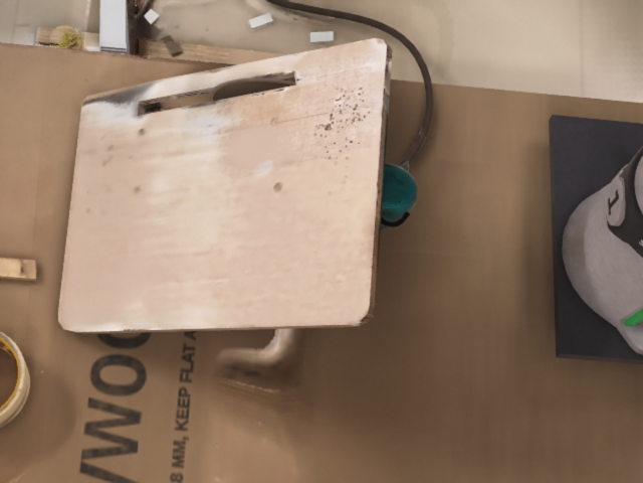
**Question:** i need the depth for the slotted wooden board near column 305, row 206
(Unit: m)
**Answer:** Around 0.909 meters.

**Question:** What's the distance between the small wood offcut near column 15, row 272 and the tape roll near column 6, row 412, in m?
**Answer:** Roughly 0.136 meters.

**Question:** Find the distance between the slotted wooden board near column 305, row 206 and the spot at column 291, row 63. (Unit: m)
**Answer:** It's about 0.127 meters.

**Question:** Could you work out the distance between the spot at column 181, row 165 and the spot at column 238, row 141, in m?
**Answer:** Best guess: 0.062 meters.

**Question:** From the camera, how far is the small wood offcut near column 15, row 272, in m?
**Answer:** Maybe 1.048 meters.

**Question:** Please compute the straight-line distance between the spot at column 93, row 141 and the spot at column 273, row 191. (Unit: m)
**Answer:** ~0.225 meters

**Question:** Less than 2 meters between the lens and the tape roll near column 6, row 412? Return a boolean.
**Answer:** true

